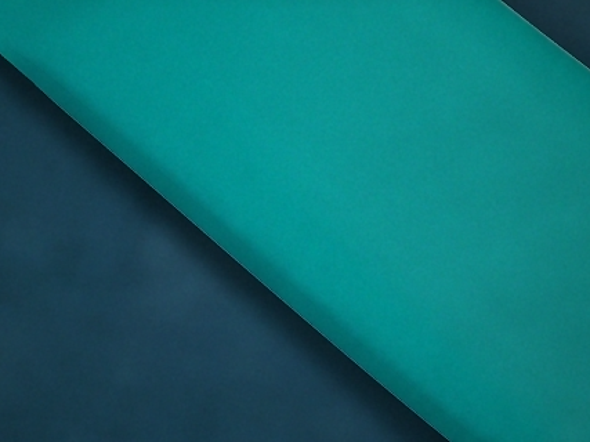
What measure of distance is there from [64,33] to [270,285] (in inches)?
3.02

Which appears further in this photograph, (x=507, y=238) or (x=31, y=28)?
(x=31, y=28)

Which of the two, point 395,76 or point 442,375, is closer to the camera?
point 442,375

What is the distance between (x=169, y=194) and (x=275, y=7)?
0.162 ft

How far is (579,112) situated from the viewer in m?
0.59

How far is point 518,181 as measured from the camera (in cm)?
58.2

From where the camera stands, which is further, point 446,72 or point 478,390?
point 446,72

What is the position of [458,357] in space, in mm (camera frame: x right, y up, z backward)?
(33, -28, -562)

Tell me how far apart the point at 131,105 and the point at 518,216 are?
0.09 m

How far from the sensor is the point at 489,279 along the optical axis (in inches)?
22.44

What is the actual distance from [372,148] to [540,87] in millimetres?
40

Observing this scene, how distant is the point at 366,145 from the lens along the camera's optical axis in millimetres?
588

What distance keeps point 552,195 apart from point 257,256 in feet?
0.21

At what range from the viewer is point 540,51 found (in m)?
0.60

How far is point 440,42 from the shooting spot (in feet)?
1.98

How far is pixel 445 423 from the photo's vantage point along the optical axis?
0.56 metres

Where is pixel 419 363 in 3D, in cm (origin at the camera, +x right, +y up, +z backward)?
(2.5, -2.9, -56.3)

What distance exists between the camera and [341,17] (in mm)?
607

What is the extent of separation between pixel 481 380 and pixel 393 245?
0.04 m

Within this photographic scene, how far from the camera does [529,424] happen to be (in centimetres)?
55.3

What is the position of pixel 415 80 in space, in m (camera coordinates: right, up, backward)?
(0.026, 0.030, -0.597)
